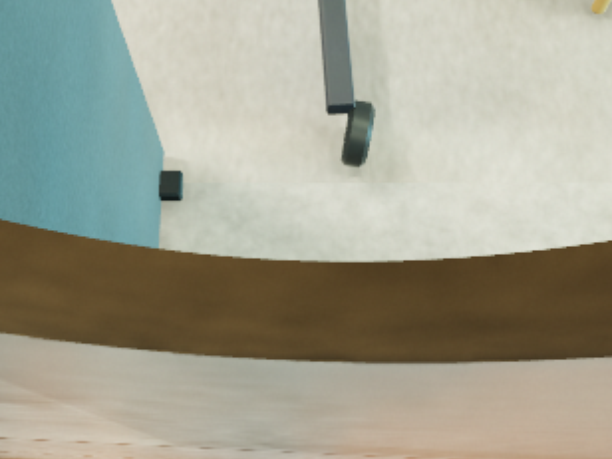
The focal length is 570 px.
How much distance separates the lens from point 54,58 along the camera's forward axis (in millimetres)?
440

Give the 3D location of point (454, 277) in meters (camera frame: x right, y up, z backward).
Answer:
(0.005, -0.002, -0.019)

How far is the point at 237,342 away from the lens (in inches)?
1.11

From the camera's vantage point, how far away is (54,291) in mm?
21

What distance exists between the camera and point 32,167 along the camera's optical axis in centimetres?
38.7

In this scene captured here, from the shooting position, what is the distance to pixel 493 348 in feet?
0.090

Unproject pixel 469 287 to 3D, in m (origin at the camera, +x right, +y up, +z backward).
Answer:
(0.006, -0.002, -0.020)

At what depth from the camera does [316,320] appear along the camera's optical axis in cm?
2.4

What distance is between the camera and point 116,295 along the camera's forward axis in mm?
22

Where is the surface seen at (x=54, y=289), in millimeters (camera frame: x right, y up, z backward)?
(-10, -2, -21)

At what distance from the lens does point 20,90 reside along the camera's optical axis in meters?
0.377

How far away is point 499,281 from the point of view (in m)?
0.019
